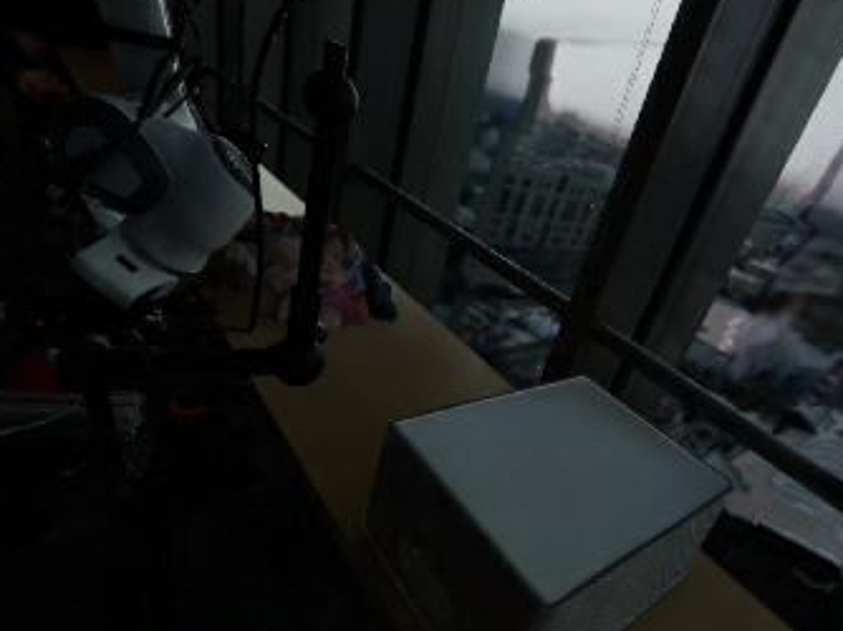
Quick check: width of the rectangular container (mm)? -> roughly 389 millimeters
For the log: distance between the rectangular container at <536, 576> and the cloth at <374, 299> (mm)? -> 805 millimeters or so.
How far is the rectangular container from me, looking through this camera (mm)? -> 446 millimeters.
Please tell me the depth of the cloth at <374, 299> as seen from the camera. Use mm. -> About 1119 millimeters from the camera.
